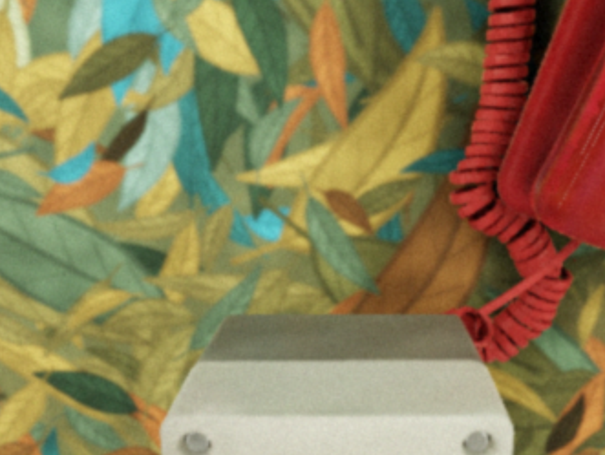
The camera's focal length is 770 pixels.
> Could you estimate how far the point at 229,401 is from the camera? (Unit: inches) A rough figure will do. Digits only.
7
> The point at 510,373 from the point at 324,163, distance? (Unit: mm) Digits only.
105
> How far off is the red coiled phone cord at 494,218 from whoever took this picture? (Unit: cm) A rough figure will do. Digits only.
25
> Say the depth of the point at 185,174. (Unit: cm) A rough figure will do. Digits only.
28
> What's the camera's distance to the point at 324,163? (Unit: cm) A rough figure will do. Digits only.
27
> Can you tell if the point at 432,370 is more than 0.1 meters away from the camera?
Yes
